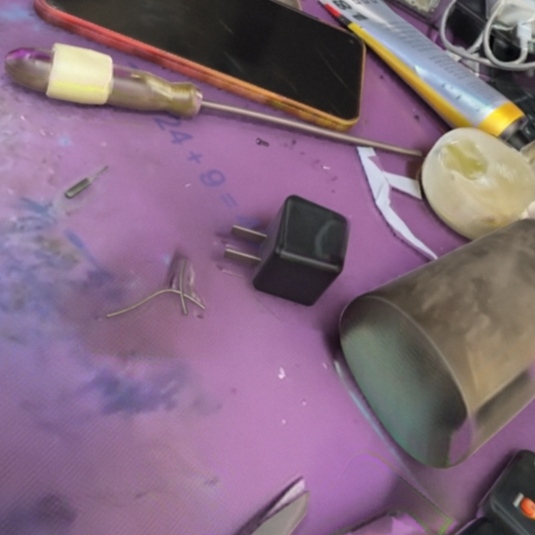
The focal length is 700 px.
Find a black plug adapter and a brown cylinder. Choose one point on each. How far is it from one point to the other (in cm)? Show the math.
Black plug adapter: at (292, 266), depth ~ 26.8 cm
Brown cylinder: at (428, 368), depth ~ 24.8 cm
Difference across the image ~ 6.1 cm
Depth difference = 26.8 - 24.8 = 2.0 cm
Distance = sqrt(difference across the image**2 + depth difference**2) = sqrt(6.1**2 + 2.0**2) = 6.4 cm
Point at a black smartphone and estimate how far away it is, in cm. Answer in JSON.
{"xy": [274, 41], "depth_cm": 37.1}
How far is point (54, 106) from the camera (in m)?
0.30
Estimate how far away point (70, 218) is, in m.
0.27
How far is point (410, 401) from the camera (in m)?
0.26
